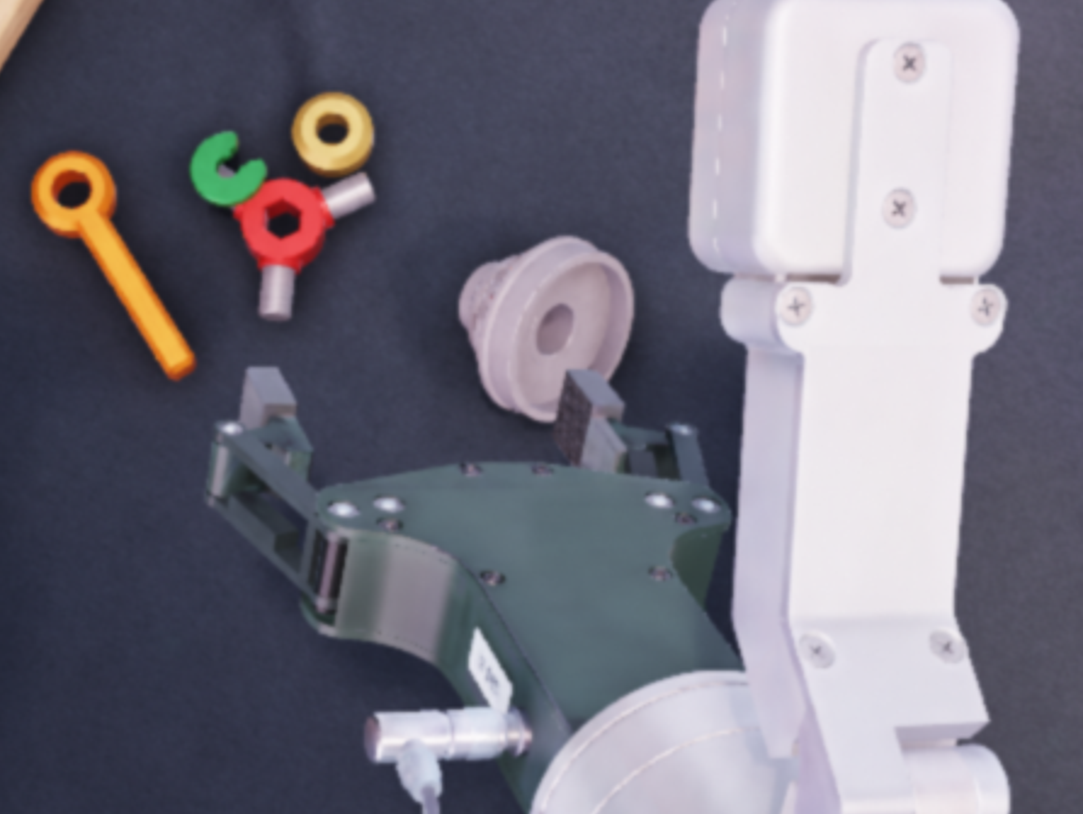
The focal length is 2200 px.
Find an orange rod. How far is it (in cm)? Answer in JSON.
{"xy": [93, 215], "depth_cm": 69.0}
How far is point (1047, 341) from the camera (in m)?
0.69
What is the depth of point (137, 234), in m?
0.70
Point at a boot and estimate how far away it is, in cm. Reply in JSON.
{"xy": [523, 300], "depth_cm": 64.3}
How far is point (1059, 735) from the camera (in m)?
0.67
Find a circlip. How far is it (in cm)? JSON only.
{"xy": [205, 168], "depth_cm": 68.7}
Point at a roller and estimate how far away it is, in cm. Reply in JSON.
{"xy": [314, 159], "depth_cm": 69.2}
